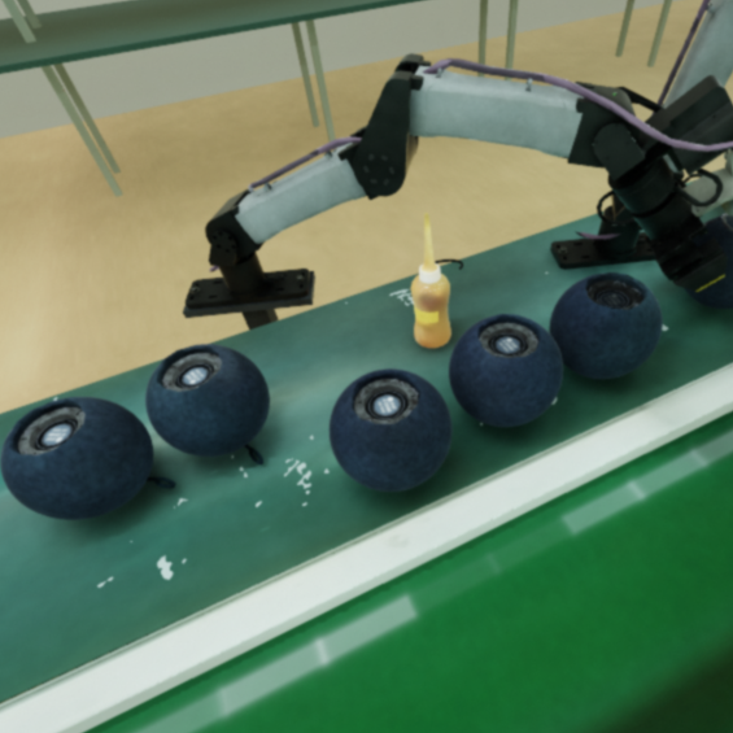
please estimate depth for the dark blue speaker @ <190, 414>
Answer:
It's roughly 48.6 centimetres from the lens.
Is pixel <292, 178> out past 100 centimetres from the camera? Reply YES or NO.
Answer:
NO
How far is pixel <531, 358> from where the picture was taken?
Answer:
Roughly 45.1 centimetres.
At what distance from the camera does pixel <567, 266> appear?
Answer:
72.8 centimetres or so.
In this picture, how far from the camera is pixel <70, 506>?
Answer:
Looks like 46.7 centimetres.
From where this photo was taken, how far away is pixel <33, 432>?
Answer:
49.1 centimetres or so.
